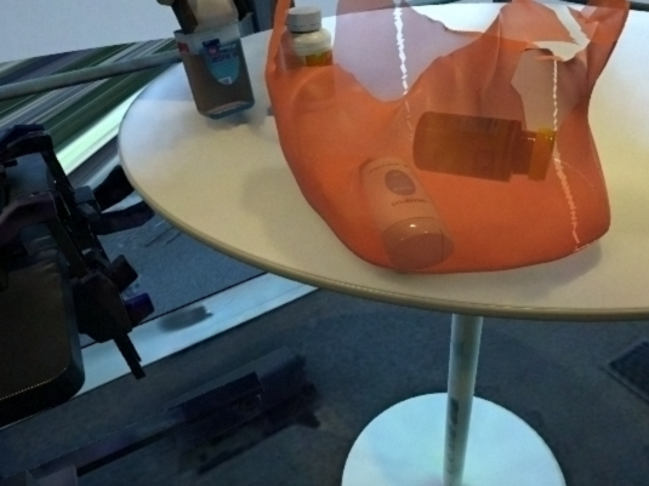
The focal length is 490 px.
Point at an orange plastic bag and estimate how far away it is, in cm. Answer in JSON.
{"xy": [433, 210], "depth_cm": 28.3}
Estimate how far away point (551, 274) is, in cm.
32.0
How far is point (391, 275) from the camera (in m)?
0.326
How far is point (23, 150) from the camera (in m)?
0.592
